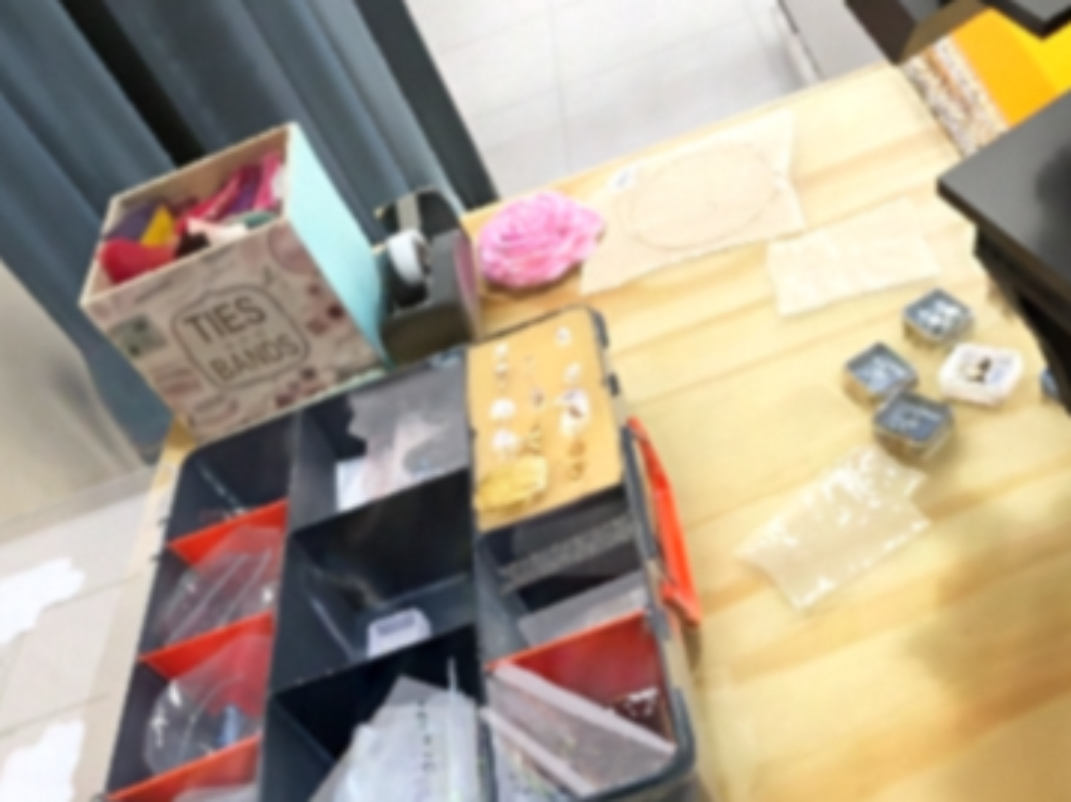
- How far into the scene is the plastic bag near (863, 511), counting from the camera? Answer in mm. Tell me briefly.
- Measured from the camera, the plastic bag near (863, 511) is 390 millimeters away.
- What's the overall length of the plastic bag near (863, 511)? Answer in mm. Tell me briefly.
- The longest side of the plastic bag near (863, 511) is approximately 63 millimeters.
